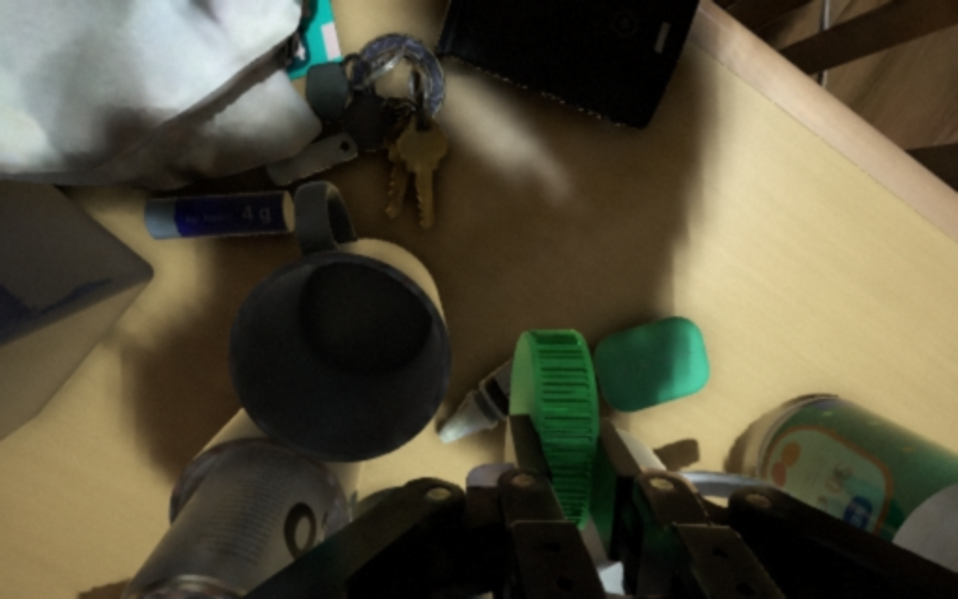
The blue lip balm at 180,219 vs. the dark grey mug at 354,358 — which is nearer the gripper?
the dark grey mug

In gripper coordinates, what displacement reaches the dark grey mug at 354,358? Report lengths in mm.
83 mm left, 19 mm down, 155 mm forward

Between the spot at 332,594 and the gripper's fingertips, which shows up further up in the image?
the gripper's fingertips

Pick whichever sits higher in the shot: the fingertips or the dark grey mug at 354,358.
the dark grey mug at 354,358

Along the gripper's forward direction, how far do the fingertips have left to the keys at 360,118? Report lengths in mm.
roughly 147 mm

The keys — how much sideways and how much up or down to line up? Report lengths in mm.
74 mm left, 105 mm up

